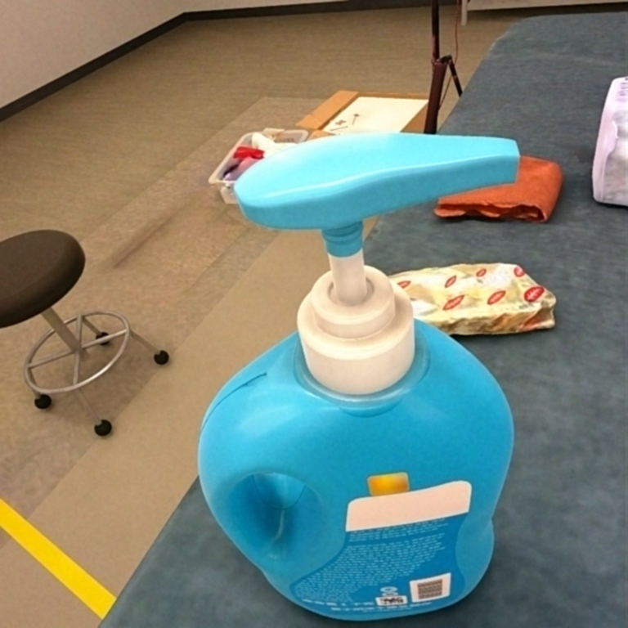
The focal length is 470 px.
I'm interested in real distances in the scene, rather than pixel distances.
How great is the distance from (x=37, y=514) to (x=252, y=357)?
69.1cm

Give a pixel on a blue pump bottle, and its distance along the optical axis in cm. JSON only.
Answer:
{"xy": [384, 470], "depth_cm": 15.4}

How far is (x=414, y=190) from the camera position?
10.0 cm

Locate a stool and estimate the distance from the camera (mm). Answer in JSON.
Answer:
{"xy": [56, 253], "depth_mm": 1148}

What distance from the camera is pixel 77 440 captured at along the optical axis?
4.446 ft

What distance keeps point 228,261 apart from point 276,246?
196 mm

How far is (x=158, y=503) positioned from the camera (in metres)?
1.173

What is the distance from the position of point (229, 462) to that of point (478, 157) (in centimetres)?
12.7

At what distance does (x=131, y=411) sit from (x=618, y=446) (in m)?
1.317

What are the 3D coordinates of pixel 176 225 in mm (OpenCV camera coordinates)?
(-610, -393, 2084)

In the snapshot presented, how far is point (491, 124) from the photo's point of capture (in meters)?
0.687

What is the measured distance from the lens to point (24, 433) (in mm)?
1408

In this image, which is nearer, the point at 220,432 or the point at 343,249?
the point at 343,249

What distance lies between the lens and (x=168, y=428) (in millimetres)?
1328

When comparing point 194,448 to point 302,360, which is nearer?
point 302,360

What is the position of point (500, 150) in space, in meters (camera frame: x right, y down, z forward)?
(0.038, -0.034, 0.097)

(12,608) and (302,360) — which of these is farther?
(12,608)

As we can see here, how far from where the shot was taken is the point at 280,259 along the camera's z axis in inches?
69.89

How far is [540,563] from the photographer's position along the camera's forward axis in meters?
0.292
